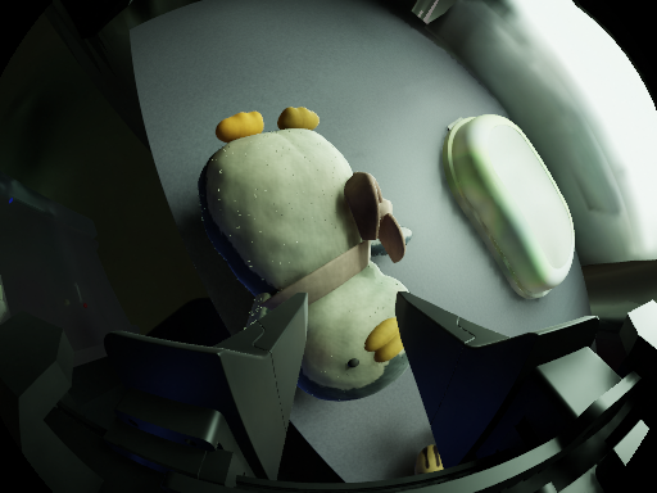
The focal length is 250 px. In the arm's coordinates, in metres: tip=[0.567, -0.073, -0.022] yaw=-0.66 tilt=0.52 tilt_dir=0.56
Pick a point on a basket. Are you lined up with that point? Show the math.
Basket: at (489, 159)
Where the gripper would land: (330, 301)
Gap right in the picture ≈ 0.209 m
Gap up in the picture ≈ 0.158 m
Picture right, in the arm's axes = (cos(yaw), sin(yaw)) = (cos(-0.66), sin(-0.66)) = (0.790, -0.613)
Picture up, in the arm's axes = (-sin(yaw), cos(yaw)) = (0.613, 0.790)
Move = gap right × picture right + gap up × picture up = 0.209 × (0.790, -0.613) + 0.158 × (0.613, 0.790) = (0.262, -0.003) m
New position = tip + move = (0.567, -0.073) + (0.262, -0.003) = (0.829, -0.076) m
Distance to move = √(0.262² + (-0.003)²) = 0.262 m
Lined up (within 0.02 m)? 0.262 ≥ 0.02, so no
